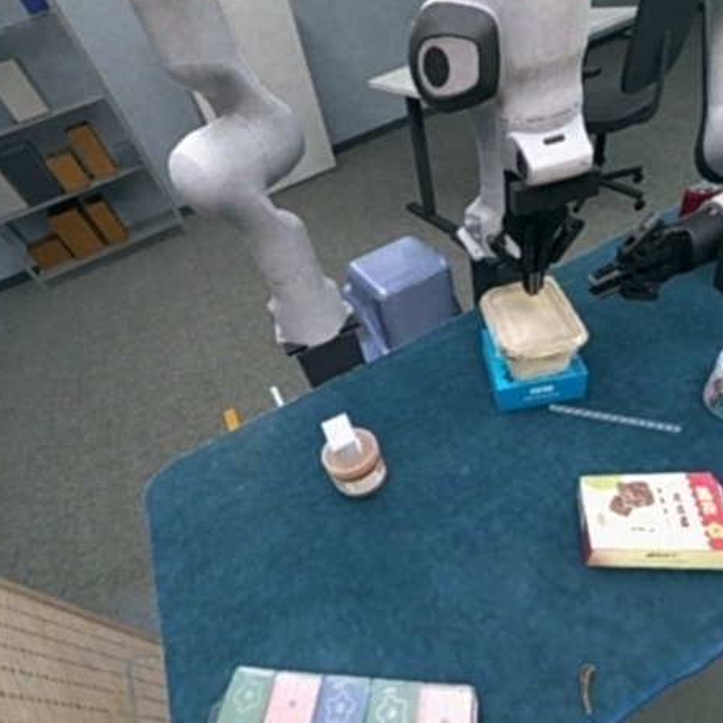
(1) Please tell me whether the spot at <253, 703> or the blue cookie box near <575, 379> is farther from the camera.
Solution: The blue cookie box near <575, 379> lies farther out.
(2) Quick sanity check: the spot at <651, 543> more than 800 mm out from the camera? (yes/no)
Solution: No
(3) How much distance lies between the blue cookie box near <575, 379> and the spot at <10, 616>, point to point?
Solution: That's roughly 1138 mm.
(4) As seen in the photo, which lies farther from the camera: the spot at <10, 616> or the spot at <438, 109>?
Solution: The spot at <10, 616>, it's more distant.
